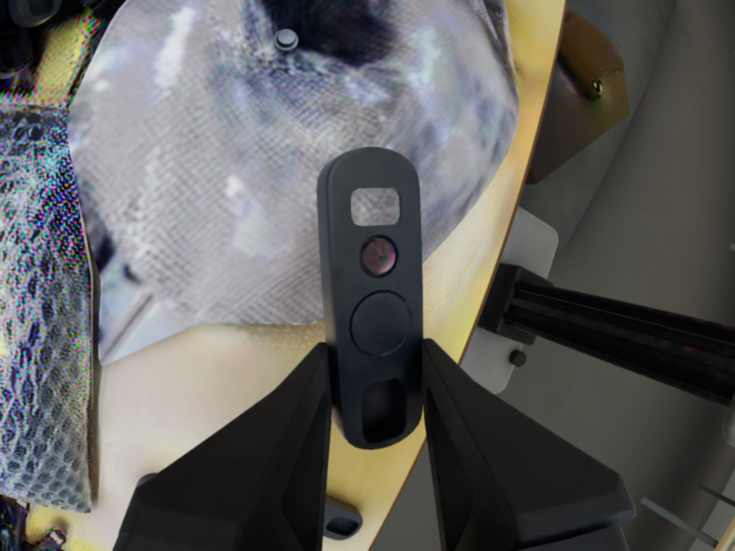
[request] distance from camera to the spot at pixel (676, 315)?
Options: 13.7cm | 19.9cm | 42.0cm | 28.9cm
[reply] 42.0cm
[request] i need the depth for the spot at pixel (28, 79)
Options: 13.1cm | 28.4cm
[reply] 13.1cm
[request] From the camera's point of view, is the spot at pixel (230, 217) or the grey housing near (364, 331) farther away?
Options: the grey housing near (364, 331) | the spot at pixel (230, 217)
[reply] the spot at pixel (230, 217)
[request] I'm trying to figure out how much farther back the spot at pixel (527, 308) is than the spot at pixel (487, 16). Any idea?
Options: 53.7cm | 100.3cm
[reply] 53.7cm
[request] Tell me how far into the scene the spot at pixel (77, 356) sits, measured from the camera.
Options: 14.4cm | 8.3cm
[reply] 14.4cm
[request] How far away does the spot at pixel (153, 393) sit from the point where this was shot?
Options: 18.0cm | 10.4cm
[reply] 18.0cm
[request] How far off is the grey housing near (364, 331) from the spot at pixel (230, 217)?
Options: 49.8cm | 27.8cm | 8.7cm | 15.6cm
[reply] 8.7cm
